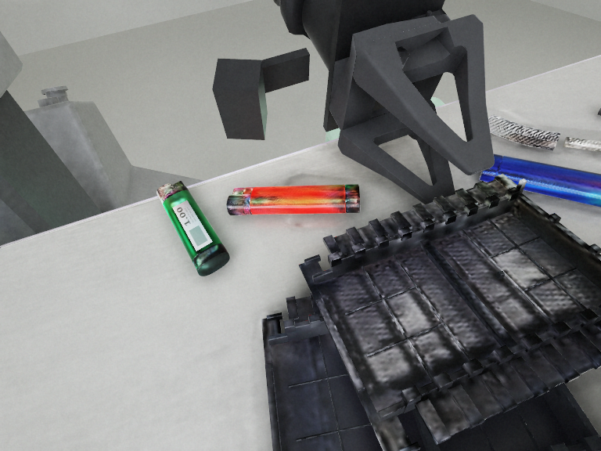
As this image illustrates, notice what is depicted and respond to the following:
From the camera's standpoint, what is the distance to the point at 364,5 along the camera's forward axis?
17.3cm

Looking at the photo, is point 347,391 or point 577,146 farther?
point 577,146

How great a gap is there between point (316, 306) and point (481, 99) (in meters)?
0.131

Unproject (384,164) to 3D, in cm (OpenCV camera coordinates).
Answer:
(5.1, -3.7, 20.9)

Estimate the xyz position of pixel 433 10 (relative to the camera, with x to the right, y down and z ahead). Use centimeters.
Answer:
(7.5, -12.1, 19.4)

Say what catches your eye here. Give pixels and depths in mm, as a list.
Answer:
- red lighter (282, 200): 219 mm
- black tray (462, 363): 132 mm
- green lighter (209, 243): 200 mm

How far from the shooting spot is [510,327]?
5.49 inches

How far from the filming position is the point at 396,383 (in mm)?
130

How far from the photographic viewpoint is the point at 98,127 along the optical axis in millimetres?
606

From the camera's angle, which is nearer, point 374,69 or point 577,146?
point 374,69

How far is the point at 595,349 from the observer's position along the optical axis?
0.119 meters

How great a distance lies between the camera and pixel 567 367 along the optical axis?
0.116 m

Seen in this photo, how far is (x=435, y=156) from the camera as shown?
0.212 meters

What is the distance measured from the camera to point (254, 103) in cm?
18.9

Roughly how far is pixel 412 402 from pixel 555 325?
5.9cm

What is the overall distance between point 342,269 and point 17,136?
1.257 ft

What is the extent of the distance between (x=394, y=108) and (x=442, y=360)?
0.118 metres

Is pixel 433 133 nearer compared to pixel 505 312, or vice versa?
pixel 505 312
